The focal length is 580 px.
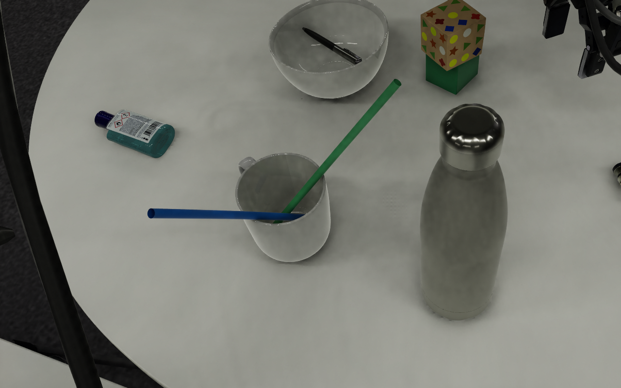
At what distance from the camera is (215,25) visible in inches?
36.22

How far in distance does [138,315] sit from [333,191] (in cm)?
25.8

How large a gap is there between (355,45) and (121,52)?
376mm

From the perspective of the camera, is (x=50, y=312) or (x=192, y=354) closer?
(x=192, y=354)

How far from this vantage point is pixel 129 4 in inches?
39.14

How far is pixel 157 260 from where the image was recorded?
0.671 m

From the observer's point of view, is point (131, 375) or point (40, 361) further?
point (131, 375)

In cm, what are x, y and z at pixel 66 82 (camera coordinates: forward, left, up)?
(89.3, 37.3, 17.0)

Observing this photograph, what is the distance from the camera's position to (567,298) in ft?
1.866

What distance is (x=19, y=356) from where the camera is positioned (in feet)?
2.077

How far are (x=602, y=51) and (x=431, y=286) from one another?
248mm

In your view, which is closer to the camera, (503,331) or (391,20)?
(503,331)

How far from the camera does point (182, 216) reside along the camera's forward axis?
0.468m

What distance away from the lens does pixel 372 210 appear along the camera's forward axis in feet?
2.183

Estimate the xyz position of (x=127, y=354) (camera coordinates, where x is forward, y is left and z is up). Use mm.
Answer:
(607, 190, -167)

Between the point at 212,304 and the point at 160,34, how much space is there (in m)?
0.499

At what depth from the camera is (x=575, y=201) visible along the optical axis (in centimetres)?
63.2
